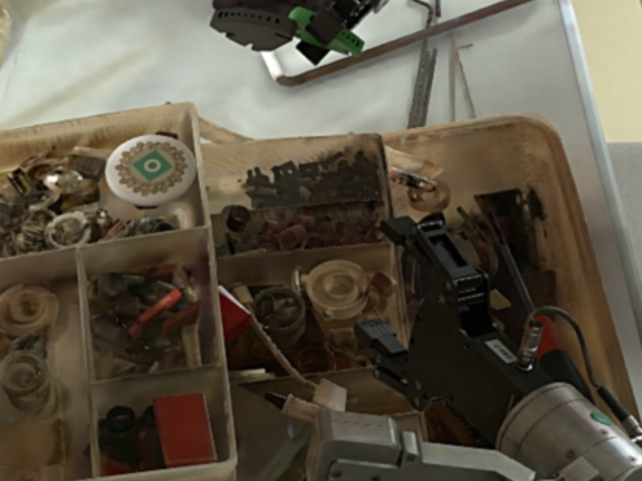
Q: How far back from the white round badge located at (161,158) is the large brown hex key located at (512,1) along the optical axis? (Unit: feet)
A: 1.0 ft
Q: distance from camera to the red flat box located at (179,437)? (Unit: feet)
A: 4.1 ft
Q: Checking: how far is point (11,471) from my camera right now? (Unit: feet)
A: 4.2 ft
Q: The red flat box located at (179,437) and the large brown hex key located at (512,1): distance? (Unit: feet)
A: 2.0 ft
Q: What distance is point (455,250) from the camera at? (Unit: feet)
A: 3.9 ft
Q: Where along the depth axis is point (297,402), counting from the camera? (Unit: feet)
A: 4.4 ft
